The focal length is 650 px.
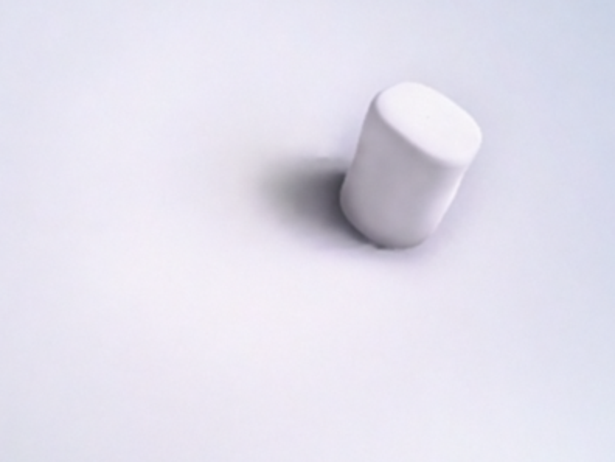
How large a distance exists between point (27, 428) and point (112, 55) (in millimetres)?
82

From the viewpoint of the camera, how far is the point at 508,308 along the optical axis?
12.1 centimetres

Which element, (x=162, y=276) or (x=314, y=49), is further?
(x=314, y=49)

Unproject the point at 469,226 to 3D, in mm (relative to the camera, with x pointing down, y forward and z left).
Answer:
(-1, 132, -32)

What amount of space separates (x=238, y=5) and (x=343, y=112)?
4.3cm

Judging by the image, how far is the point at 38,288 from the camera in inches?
3.79

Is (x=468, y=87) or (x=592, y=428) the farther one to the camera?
(x=468, y=87)

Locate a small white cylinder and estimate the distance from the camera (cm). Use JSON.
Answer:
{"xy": [420, 148], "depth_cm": 10.7}

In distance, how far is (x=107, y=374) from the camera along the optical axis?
0.299 ft

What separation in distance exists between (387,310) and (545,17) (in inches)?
5.27

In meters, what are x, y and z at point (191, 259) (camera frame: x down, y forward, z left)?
(0.005, 0.108, 0.019)

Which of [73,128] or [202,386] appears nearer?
[202,386]

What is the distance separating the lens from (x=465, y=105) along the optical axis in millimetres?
160

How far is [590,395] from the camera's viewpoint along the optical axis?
0.374 ft

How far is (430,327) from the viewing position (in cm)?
11.3

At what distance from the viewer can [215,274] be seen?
0.352 ft

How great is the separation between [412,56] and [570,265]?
67 mm

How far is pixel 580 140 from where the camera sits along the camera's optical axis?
0.163 m
